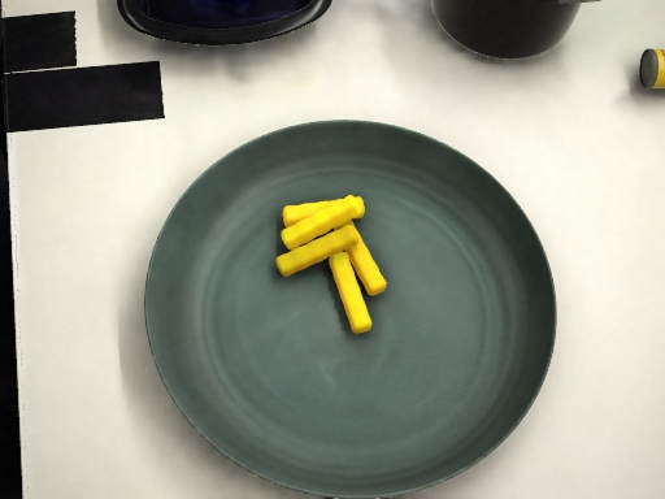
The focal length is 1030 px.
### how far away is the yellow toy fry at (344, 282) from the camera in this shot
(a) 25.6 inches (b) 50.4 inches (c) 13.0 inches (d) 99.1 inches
a

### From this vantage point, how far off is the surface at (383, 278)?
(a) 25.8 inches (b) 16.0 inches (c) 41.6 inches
a

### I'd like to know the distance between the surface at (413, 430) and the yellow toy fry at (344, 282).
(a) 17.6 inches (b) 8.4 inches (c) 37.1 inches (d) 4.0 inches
d

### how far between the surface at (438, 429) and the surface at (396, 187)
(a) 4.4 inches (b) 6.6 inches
b

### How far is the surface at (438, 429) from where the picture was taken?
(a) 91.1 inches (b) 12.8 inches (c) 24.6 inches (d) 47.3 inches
c

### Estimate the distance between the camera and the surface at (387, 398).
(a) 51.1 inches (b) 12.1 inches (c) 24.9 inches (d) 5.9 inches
c

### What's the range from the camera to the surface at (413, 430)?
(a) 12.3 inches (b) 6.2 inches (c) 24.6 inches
c

